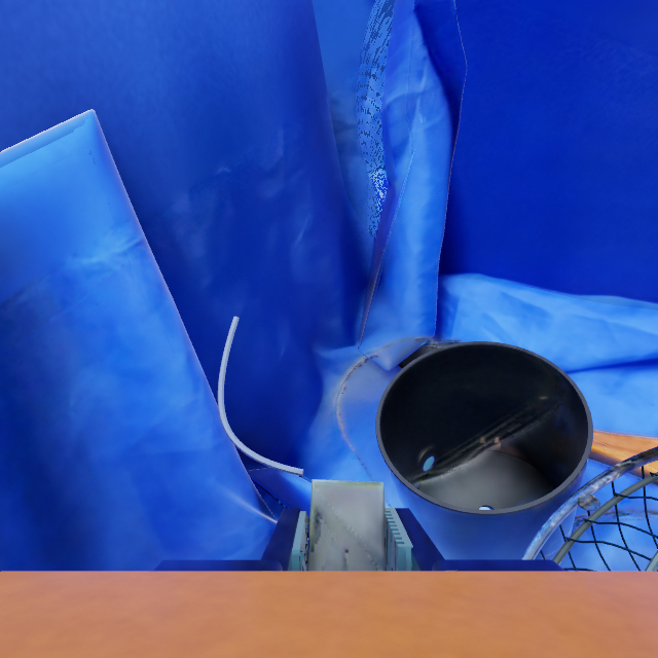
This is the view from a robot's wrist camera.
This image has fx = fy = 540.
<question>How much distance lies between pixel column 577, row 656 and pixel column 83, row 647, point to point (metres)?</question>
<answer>approx 0.064 metres</answer>
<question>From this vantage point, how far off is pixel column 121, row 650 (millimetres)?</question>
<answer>I'd estimate 70 millimetres.</answer>
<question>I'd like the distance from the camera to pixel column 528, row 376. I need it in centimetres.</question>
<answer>Depth: 31.2 centimetres.</answer>
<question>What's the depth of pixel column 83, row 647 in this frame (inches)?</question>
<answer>That's 2.8 inches.</answer>
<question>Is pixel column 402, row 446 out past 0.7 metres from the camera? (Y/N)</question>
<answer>N</answer>
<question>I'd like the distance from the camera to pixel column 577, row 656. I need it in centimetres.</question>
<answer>Around 6.8 centimetres.</answer>
